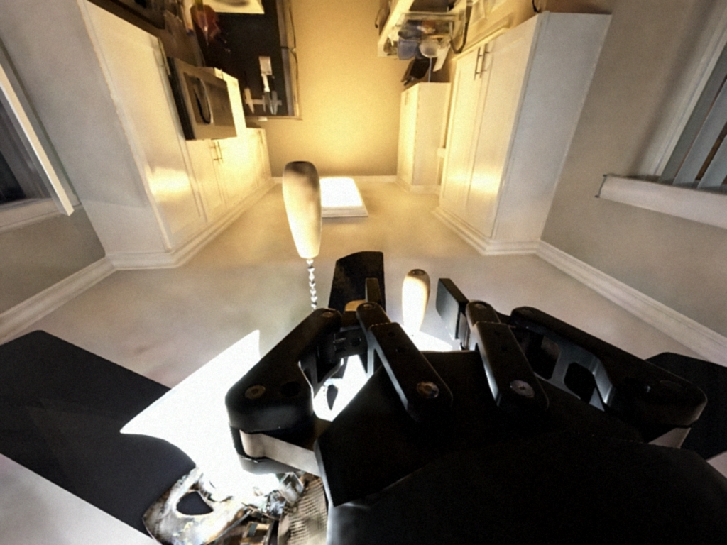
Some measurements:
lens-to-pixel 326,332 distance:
0.108 metres
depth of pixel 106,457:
0.331 metres
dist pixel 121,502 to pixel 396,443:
0.424 metres
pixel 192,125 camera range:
1.550 metres
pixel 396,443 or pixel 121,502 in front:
pixel 396,443
